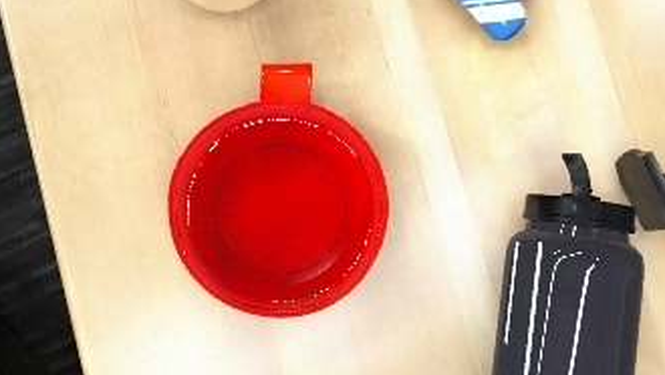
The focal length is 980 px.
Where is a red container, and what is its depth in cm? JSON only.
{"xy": [264, 226], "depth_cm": 65.4}
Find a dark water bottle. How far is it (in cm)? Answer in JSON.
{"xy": [595, 323], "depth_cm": 60.6}
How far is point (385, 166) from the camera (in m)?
0.704
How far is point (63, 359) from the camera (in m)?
1.618
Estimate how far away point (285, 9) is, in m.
0.714
